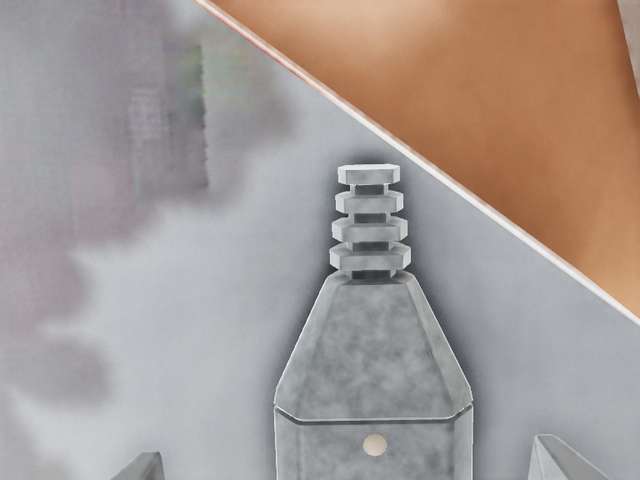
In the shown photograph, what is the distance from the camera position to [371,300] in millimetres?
115

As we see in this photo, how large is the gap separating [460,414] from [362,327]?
0.023 metres

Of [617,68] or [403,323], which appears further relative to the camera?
[617,68]

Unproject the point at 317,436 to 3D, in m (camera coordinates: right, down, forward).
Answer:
(0.000, 0.032, 0.118)

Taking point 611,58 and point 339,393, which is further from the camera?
point 611,58

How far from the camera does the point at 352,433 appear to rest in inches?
4.65

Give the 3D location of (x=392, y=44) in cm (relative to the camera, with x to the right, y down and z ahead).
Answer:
(8.5, -22.7, 84.2)

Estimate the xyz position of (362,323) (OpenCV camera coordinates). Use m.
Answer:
(0.007, 0.013, 0.115)

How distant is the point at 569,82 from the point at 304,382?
2.663ft

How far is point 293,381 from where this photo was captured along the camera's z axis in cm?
12.0

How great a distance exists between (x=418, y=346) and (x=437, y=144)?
30.36 inches

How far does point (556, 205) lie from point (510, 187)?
0.061 metres

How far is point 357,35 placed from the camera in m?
0.841

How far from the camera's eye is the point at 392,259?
0.373 feet

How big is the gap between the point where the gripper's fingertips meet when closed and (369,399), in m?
0.012

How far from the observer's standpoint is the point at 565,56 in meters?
0.839

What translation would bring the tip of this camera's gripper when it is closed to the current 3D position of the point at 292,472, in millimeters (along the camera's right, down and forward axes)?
(-9, 3, 9)

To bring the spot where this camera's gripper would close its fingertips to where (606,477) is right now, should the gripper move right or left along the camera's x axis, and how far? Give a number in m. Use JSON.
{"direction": "right", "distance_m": 0.032}

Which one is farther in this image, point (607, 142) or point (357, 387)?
point (607, 142)

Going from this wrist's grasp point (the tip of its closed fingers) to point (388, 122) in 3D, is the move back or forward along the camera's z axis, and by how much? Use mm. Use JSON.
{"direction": "forward", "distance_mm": 749}

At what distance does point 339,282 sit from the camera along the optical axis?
11.6 centimetres

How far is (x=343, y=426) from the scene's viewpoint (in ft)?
0.386

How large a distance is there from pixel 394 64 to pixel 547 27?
0.587ft

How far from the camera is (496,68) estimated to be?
844 millimetres

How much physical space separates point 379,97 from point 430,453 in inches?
30.18
